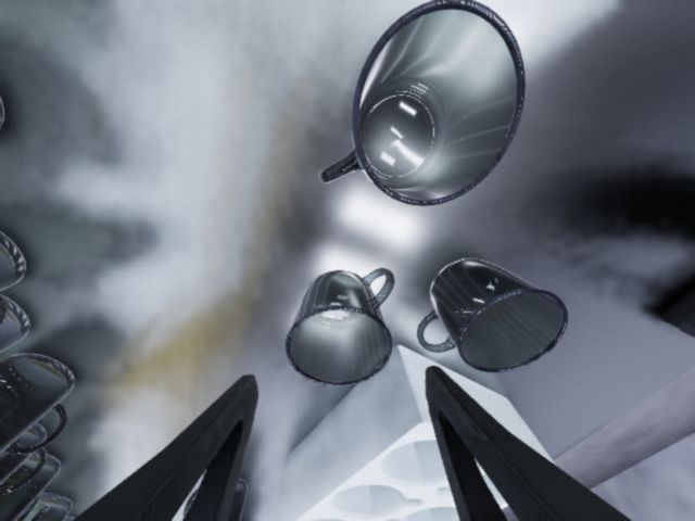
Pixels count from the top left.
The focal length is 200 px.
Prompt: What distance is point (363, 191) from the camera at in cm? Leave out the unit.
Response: 12.1

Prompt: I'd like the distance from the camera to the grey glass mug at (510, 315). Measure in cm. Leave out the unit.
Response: 13.4

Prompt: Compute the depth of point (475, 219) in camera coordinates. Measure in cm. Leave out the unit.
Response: 13.0

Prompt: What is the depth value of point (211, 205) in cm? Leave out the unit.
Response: 12.1

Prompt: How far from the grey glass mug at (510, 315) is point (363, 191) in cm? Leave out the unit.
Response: 12.5

